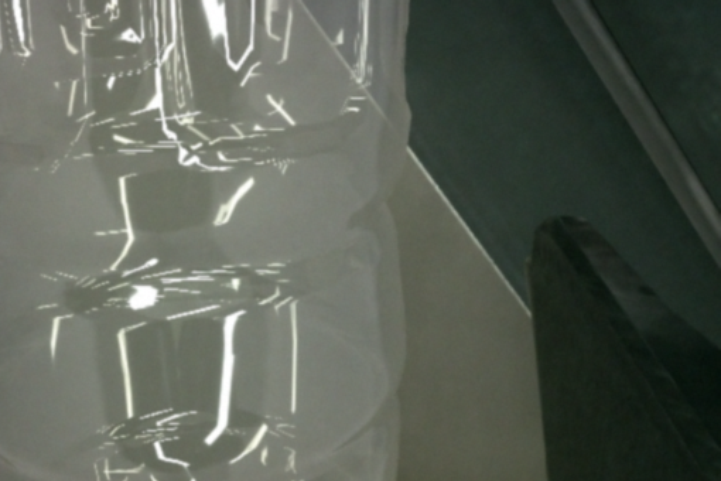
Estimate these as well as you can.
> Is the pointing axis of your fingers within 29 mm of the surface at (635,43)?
No
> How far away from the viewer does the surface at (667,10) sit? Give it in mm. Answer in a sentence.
In this image, the depth of the surface at (667,10) is roughly 142 mm.
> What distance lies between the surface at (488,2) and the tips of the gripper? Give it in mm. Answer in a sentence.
The distance separating the surface at (488,2) from the fingertips is 81 mm.
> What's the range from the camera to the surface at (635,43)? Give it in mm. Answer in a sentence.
The surface at (635,43) sits 143 mm from the camera.
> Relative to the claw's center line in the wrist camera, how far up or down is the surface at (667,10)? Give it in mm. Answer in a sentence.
The up/down move of the end effector in its own frame that lines it up with the surface at (667,10) is 31 mm up.
